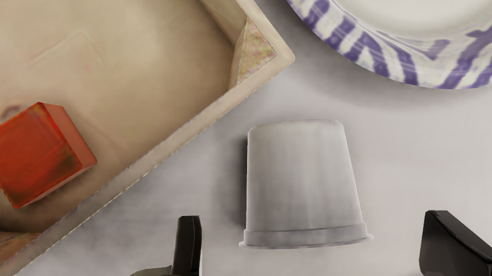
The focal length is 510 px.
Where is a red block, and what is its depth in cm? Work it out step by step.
Position in the image: (27, 164)
Edge pixels: (12, 117), (57, 188)
Size in pixels = sqrt((57 - 12)^2 + (188 - 117)^2) = 84 px
Real size: about 3.0 cm
Distance from the camera = focal length * real size / size in pixels = 510 * 3.0 / 84 = 18.2 cm
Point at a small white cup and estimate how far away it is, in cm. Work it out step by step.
Position in the image: (308, 174)
Edge pixels: (299, 119), (306, 248)
Size in pixels = sqrt((306 - 299)^2 + (248 - 119)^2) = 129 px
Real size: about 4.5 cm
Distance from the camera = focal length * real size / size in pixels = 510 * 4.5 / 129 = 17.8 cm
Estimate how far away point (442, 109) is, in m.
0.225
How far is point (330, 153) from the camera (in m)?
0.182
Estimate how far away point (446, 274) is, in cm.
14.7
